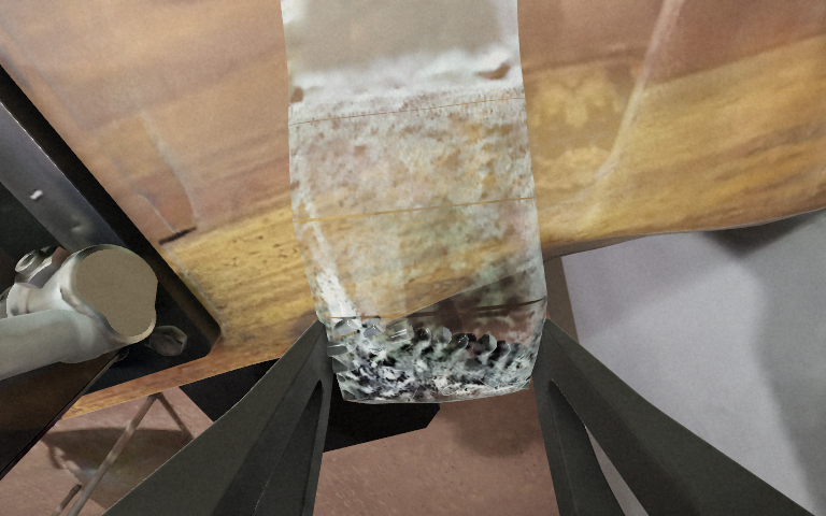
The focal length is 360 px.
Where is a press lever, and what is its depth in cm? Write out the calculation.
Position in the image: (100, 297)
Endpoints: (60, 247), (86, 361)
Size in pixels = sqrt((86 - 60)**2 + (361 - 247)**2) = 117 px
Physical size ~ 3.6 cm
Distance = focal length * physical size / size in pixels = 360 * 3.6 / 117 = 11.1 cm
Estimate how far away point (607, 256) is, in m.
0.44
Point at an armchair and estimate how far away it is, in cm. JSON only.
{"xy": [126, 434], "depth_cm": 113.8}
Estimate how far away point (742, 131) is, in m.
0.13
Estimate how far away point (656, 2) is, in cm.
10.8
